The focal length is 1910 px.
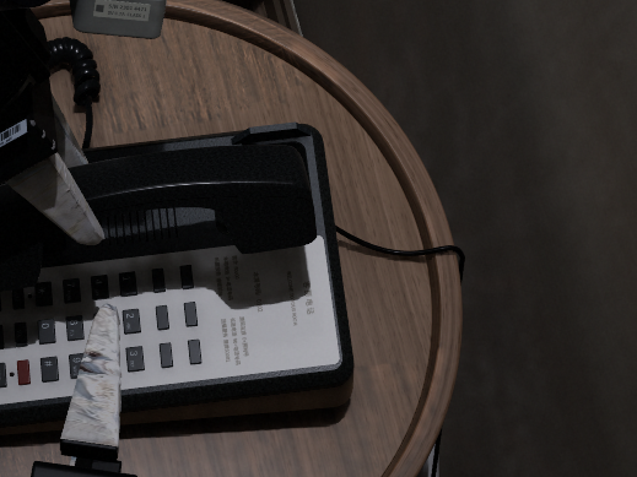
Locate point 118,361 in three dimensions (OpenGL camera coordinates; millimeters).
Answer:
(-90, -55, -851)

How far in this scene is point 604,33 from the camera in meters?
1.014

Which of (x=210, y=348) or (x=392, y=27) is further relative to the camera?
(x=392, y=27)

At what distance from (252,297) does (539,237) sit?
0.227 metres

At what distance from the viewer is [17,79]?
2.959ft

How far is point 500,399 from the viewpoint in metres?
1.328

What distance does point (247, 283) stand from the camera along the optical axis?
40.98 inches

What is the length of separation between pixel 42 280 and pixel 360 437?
19.8 centimetres

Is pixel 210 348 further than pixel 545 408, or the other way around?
pixel 545 408

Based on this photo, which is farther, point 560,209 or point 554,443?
point 554,443

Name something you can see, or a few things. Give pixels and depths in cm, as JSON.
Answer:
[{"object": "black phone handset", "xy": [258, 189], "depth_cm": 96.8}]

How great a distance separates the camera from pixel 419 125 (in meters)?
1.407

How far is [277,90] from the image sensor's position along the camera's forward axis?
115.1 centimetres

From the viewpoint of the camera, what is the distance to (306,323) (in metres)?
1.032

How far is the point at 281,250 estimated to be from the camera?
104.8cm

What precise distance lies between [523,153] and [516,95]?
1.45 inches

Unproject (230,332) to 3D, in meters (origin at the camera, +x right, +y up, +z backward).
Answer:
(-0.048, -0.051, -1.030)

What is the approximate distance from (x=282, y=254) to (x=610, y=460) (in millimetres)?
241
